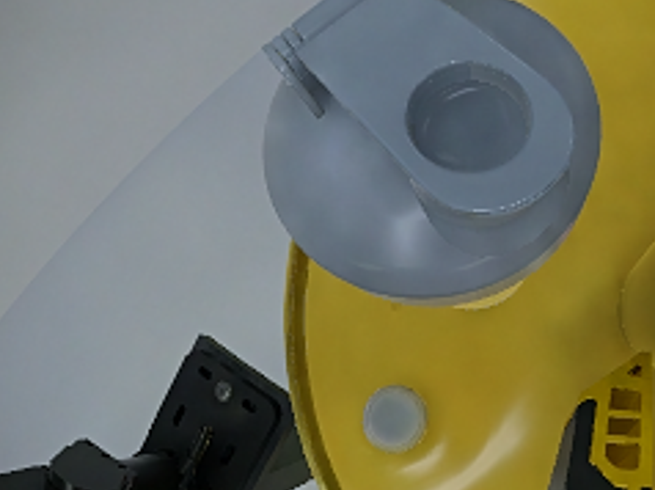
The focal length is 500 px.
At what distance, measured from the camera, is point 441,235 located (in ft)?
0.361

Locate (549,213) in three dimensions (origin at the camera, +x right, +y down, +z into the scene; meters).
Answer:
(0.048, -0.006, 0.103)

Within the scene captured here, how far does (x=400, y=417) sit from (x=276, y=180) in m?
0.180

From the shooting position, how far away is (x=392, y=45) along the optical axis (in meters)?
0.096

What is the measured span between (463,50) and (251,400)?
0.808ft

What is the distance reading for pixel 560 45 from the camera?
0.112 meters

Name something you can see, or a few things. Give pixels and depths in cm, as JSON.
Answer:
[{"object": "white cap", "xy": [386, 414], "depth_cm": 26.8}, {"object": "grey shaker lid", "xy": [463, 144], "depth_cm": 9.3}]

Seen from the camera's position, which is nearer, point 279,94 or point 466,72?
point 466,72

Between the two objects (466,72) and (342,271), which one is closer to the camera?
(466,72)

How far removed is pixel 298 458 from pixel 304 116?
0.365 m

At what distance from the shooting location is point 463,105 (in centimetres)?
9.4

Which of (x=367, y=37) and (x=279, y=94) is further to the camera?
(x=279, y=94)

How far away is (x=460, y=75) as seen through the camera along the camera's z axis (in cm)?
9.3

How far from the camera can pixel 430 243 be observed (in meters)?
0.112

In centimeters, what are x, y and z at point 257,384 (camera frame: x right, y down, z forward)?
(-4.4, 8.4, 29.8)

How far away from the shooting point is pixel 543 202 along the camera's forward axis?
3.99 inches

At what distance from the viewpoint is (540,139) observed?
0.078 metres
